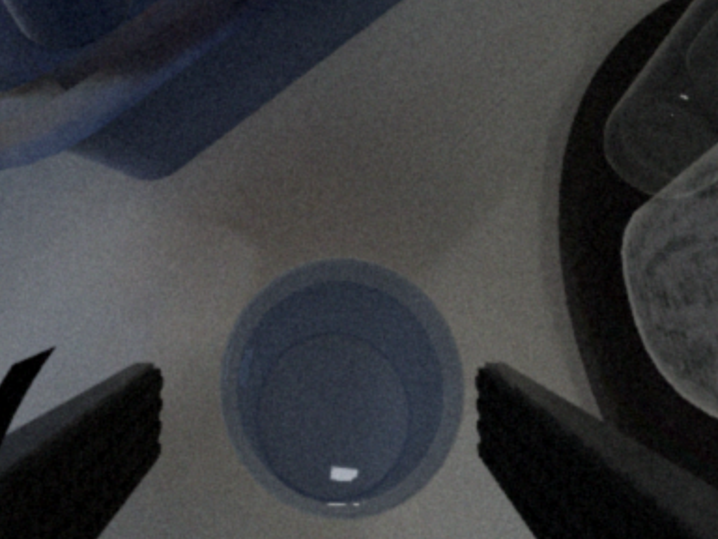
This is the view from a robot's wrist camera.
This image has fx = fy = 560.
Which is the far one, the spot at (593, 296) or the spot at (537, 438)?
spot at (593, 296)
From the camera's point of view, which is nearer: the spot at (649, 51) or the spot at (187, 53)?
spot at (187, 53)
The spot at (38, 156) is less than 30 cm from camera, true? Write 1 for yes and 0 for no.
1
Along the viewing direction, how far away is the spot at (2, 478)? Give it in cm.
7.4
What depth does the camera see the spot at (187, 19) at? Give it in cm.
12.9
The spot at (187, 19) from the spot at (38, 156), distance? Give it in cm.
5.0
